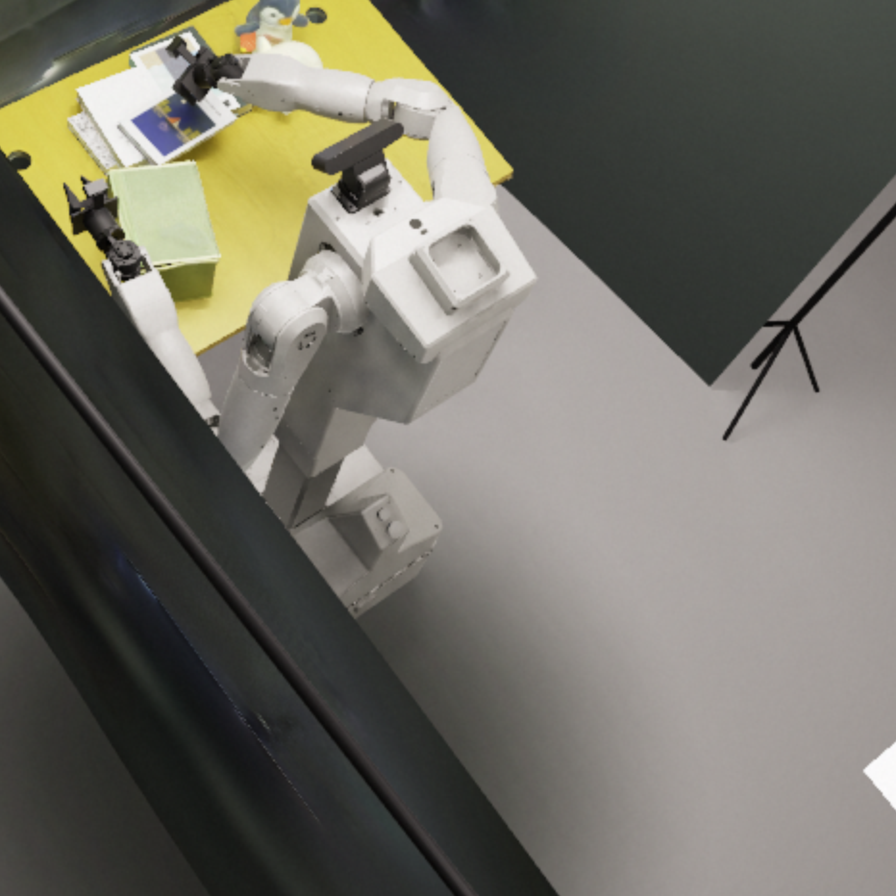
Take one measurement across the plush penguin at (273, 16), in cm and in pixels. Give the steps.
Actual span: about 16.9 cm
Edges: (234, 31), (299, 7)
Apparent span = sqrt((299 - 234)^2 + (31 - 7)^2) = 69 px
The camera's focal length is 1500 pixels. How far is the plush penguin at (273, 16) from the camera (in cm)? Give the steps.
Distance from the camera = focal length * actual span / apparent span = 1500 * 16.9 / 69 = 367.4 cm
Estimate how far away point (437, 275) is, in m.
2.520
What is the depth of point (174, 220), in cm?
331.3
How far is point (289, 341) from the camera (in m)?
2.660
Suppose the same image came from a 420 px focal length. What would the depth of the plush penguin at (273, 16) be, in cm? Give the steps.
Distance from the camera = focal length * actual span / apparent span = 420 * 16.9 / 69 = 102.9 cm
